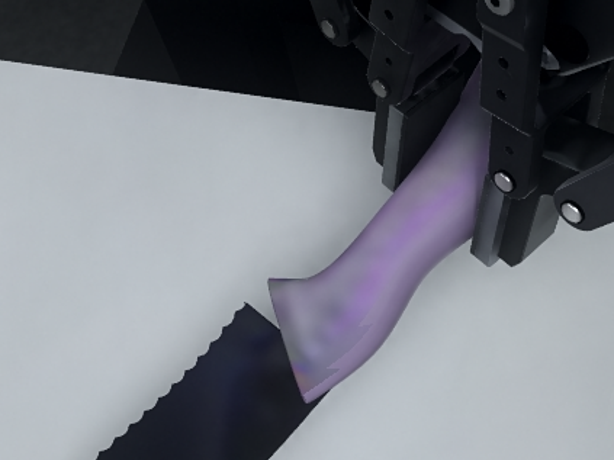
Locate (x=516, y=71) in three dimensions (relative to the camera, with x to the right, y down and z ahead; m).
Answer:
(0.041, -0.031, 0.200)

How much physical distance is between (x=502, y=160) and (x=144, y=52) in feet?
3.69

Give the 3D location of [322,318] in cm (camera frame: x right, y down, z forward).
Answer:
(0.4, 2.4, 27.5)

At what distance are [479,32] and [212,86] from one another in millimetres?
807

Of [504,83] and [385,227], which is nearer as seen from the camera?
[504,83]

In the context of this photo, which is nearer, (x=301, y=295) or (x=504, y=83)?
(x=504, y=83)

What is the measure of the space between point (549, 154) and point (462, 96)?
0.168 feet

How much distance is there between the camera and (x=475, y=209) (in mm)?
266

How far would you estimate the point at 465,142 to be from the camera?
268 millimetres

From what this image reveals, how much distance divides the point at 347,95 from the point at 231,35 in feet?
1.14

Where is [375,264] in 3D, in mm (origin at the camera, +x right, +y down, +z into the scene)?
(18, 9, 270)

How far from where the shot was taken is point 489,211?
25.3cm

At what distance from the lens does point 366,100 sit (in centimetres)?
122.8

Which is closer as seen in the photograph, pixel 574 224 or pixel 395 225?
pixel 574 224

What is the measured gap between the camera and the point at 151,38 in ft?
4.31

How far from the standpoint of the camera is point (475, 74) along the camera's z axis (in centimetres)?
27.3

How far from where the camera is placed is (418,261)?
0.881 feet

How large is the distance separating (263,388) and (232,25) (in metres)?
0.65

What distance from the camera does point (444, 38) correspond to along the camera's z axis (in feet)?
0.79

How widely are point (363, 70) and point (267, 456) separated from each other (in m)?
1.00

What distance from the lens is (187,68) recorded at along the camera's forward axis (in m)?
0.98
